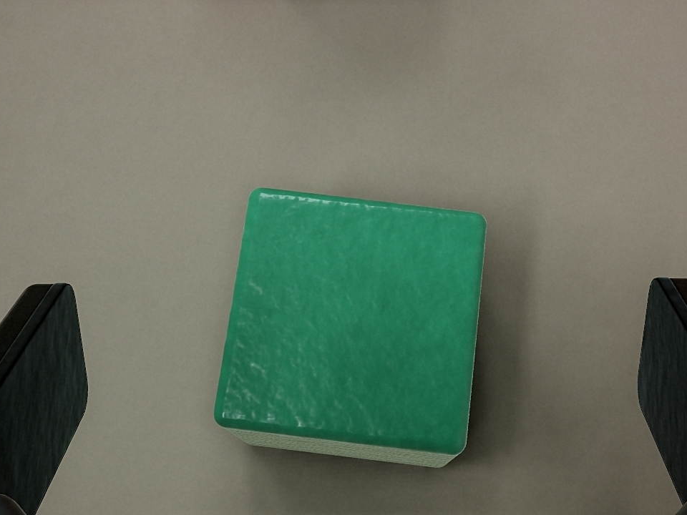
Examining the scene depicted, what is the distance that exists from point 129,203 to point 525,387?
109 millimetres

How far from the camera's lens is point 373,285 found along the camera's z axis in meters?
0.193

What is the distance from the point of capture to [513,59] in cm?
25.8

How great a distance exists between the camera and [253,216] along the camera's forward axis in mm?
197

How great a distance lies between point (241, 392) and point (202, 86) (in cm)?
10.1

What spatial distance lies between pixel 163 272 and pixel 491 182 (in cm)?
8.6

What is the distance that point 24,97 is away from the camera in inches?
10.19

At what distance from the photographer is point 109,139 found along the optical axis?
0.255 m

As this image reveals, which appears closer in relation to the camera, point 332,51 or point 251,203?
point 251,203

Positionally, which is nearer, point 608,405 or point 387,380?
point 387,380

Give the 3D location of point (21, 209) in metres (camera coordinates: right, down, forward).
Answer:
(-0.082, -0.012, 0.251)

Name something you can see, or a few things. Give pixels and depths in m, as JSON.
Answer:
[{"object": "green block", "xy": [308, 347], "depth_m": 0.190}]

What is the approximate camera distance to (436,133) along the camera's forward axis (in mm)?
253

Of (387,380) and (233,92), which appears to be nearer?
(387,380)

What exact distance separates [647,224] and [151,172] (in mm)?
127

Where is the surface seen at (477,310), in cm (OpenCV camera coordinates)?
(2.6, 1.1, 19.2)

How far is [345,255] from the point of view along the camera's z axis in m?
0.194

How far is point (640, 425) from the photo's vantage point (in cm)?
23.2
